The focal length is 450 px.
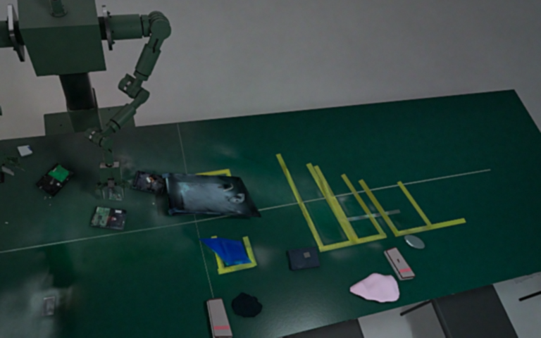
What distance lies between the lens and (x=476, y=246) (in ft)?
8.26

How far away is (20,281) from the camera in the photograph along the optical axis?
1964 mm

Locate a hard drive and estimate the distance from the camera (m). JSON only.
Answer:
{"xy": [54, 180], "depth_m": 2.190}

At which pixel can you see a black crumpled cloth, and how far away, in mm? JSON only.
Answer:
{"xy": [244, 306], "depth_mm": 2089}

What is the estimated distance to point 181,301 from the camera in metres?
2.06

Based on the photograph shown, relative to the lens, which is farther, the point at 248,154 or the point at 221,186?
the point at 248,154

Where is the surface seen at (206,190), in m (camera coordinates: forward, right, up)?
(2.274, -0.321, -0.108)

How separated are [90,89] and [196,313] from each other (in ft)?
3.92

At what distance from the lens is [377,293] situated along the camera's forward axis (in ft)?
7.31

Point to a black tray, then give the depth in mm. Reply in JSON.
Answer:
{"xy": [206, 203], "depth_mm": 2245}

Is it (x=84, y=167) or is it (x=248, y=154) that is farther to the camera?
(x=248, y=154)

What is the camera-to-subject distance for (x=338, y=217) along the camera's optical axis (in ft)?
7.98

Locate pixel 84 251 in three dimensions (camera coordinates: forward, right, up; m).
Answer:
(2.080, -0.857, -0.378)

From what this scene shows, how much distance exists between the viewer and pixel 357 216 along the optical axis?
245.7 cm

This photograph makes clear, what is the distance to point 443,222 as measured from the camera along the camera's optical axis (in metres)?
2.55

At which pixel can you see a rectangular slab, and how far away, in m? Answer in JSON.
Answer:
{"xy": [213, 304], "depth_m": 2.041}

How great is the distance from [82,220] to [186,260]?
52.9 cm

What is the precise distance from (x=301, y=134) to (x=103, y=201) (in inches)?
45.21

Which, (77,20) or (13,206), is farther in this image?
(13,206)

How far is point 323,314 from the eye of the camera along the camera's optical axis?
215.9 cm

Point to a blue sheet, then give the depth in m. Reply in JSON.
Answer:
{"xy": [234, 252], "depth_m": 2.211}

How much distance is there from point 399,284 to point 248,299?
79.0 cm
